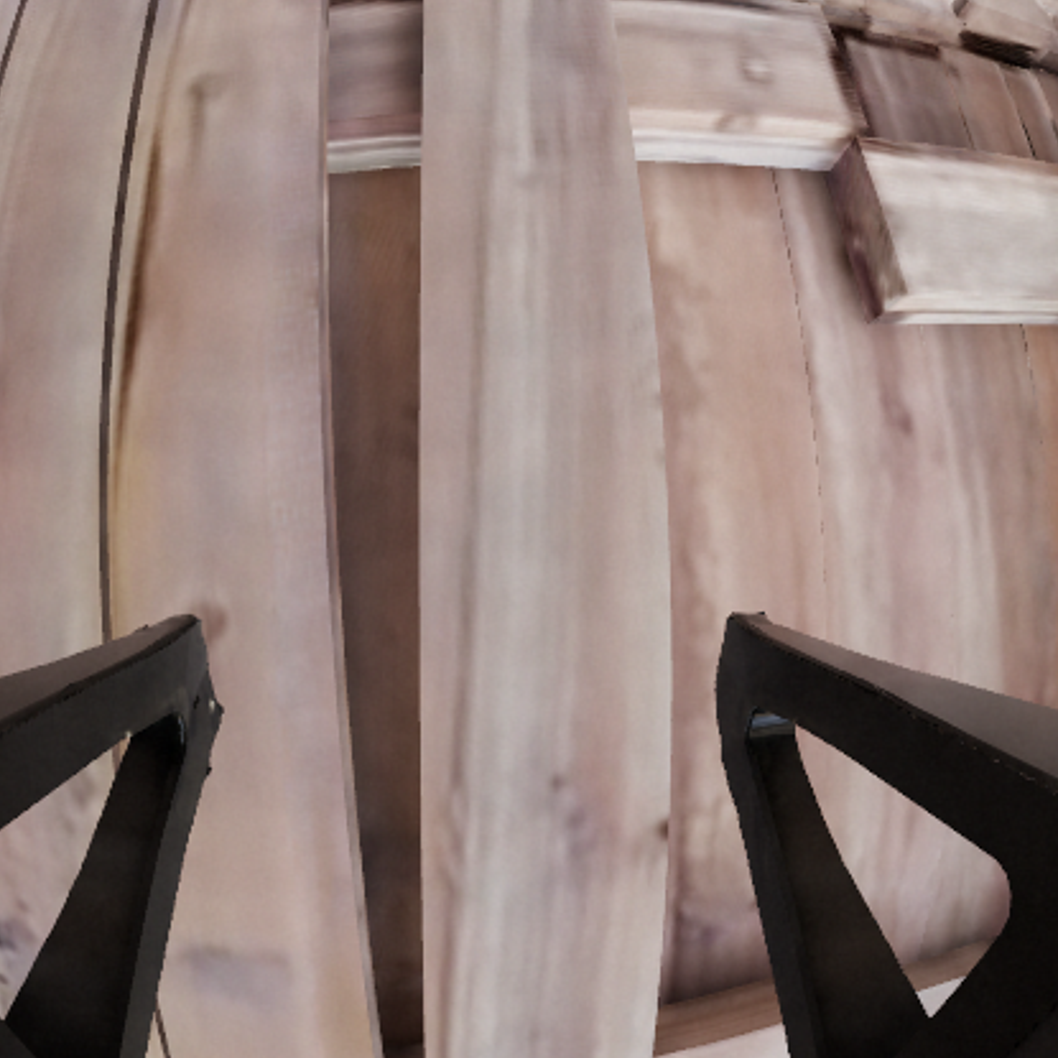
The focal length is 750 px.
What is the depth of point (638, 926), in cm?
15.0
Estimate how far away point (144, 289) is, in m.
0.176
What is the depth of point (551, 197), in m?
0.176
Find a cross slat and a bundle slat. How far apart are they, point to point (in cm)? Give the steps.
Cross slat: pixel (931, 212), depth ≈ 20.1 cm
Bundle slat: pixel (531, 595), depth ≈ 16.2 cm
Gap across the image ≈ 18.5 cm
Depth gap = 20.1 - 16.2 = 3.9 cm
Straight-line distance = √(gap across the image² + depth gap²) = √(18.5² + 3.9²) = 18.9 cm
